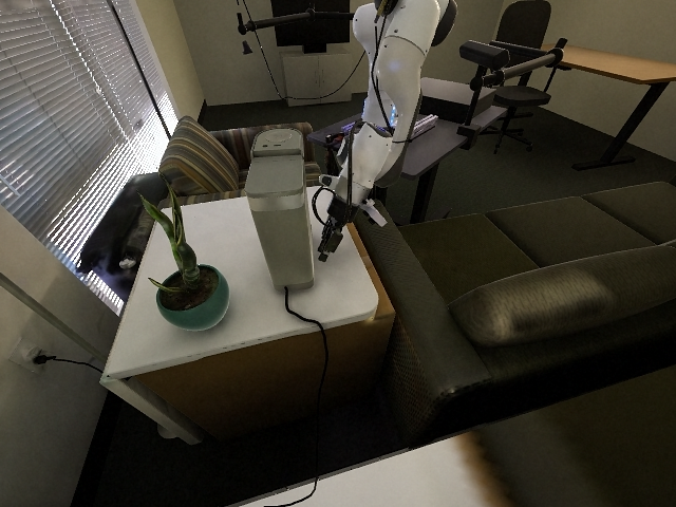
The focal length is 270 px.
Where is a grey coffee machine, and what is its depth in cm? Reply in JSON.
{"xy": [284, 238], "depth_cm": 56.7}
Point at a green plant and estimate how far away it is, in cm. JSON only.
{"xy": [195, 294], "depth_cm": 58.4}
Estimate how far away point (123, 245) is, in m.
1.123
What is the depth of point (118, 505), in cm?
91.6
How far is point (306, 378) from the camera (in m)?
0.834
